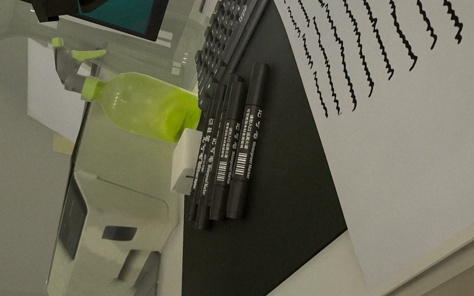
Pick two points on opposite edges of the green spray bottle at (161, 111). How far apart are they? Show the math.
Physical size ≈ 14.4 cm
Endpoints: (94, 89), (198, 123)
Apparent size = √((198 - 94)² + (123 - 89)²) = 109 px
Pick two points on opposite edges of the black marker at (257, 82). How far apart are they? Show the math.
Physical size ≈ 3.9 cm
Endpoints: (254, 104), (261, 61)
Apparent size = √((261 - 254)² + (104 - 61)²) = 44 px
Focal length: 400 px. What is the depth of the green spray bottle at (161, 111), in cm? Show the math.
Distance from the camera = focal length × physical size / apparent size = 400 × 14.4 / 109 = 52.8 cm
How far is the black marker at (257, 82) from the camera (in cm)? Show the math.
Distance from the camera = focal length × physical size / apparent size = 400 × 3.9 / 44 = 35.5 cm
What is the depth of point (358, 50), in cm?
23.1
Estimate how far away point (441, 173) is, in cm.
15.9
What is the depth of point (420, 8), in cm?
19.2
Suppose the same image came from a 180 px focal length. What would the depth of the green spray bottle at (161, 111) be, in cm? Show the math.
Distance from the camera = focal length × physical size / apparent size = 180 × 14.4 / 109 = 23.8 cm
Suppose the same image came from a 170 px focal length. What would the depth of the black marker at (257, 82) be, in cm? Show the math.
Distance from the camera = focal length × physical size / apparent size = 170 × 3.9 / 44 = 15.1 cm
